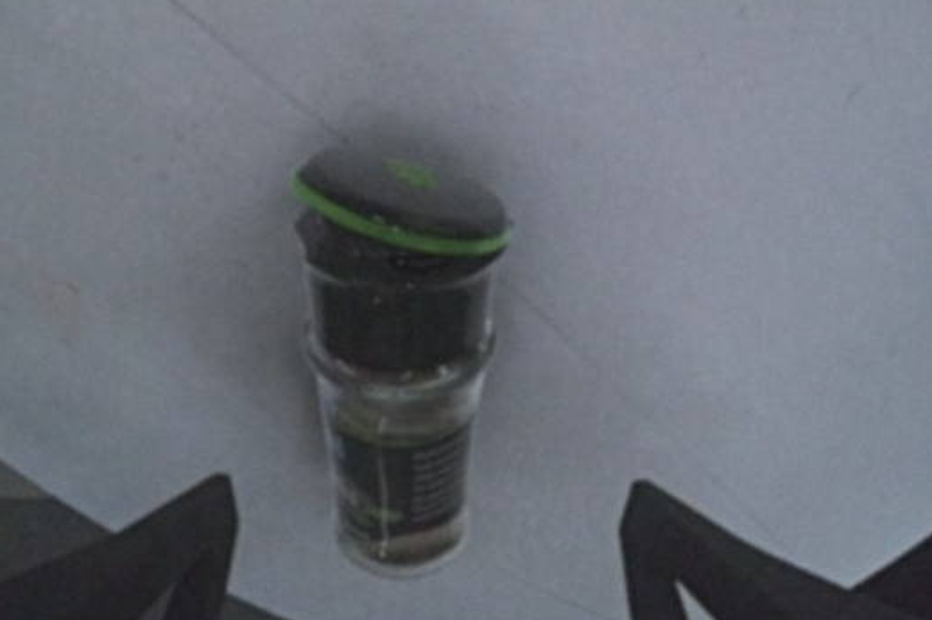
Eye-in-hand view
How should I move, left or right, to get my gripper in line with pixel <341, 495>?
left
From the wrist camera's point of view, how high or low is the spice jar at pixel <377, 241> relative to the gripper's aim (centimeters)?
4.9 centimeters up
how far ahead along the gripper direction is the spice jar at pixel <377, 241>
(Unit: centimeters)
1.3 centimeters
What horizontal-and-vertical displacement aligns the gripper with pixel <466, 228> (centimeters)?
0.6 centimeters right, then 5.2 centimeters up
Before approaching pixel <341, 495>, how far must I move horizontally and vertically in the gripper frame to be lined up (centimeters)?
2.2 centimeters left, then 2.2 centimeters down
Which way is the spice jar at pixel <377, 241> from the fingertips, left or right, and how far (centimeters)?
0.9 centimeters left
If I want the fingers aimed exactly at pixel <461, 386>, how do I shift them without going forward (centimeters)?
0.6 centimeters right, then 1.9 centimeters up
